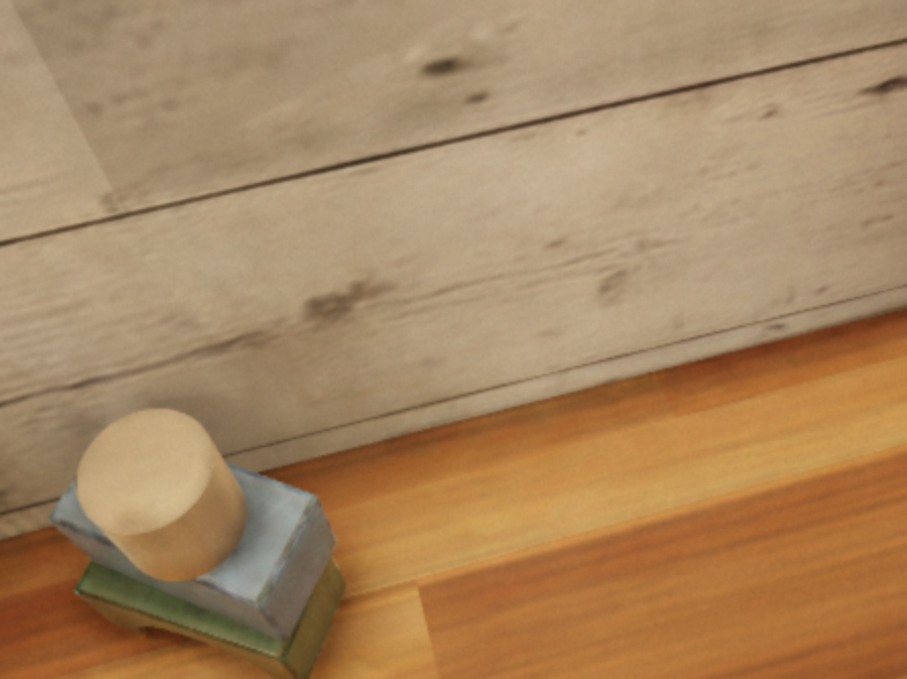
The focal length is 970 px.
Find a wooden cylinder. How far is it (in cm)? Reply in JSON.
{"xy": [161, 476], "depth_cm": 20.3}
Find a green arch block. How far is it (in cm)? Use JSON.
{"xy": [295, 665], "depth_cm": 25.0}
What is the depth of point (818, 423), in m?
0.300
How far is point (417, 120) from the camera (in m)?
0.200
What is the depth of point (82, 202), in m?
0.194
